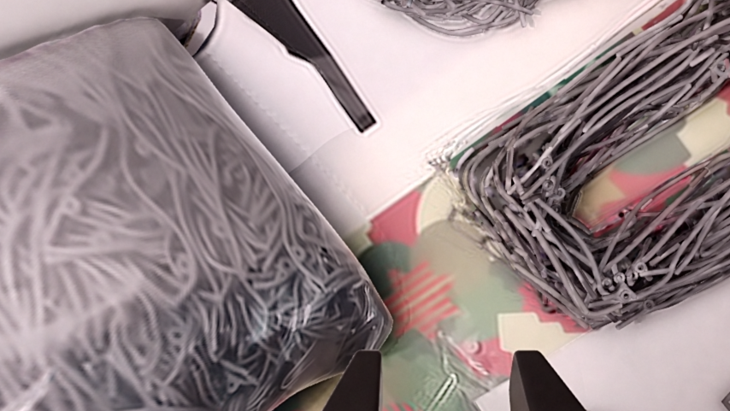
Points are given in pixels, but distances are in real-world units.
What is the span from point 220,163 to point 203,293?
6.0cm

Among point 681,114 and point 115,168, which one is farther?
point 681,114

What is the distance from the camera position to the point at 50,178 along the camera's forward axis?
0.250 meters

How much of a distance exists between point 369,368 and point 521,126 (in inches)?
8.52

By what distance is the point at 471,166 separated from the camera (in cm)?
30.8

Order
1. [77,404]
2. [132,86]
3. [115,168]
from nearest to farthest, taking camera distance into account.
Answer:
[77,404] < [115,168] < [132,86]

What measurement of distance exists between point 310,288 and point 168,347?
0.195ft

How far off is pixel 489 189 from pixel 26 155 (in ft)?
0.594

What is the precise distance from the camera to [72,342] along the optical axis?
0.231 meters

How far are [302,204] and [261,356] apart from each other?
0.068m

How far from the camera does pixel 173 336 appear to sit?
0.781ft

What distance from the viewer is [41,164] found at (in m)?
0.252

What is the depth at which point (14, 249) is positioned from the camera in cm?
23.6

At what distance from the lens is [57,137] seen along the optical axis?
0.854ft

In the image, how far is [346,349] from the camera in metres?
0.296

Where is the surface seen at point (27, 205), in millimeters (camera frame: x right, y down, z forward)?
(-117, 0, 243)

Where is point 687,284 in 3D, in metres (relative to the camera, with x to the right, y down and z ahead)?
(0.140, 0.034, 0.286)

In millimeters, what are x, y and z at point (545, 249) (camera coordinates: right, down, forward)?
(74, 18, 275)

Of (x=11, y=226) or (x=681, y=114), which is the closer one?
(x=11, y=226)

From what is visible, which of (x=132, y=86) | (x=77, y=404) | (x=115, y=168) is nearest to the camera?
(x=77, y=404)

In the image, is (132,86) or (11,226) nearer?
(11,226)

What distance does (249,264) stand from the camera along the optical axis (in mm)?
259

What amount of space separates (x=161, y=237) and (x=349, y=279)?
3.05 inches
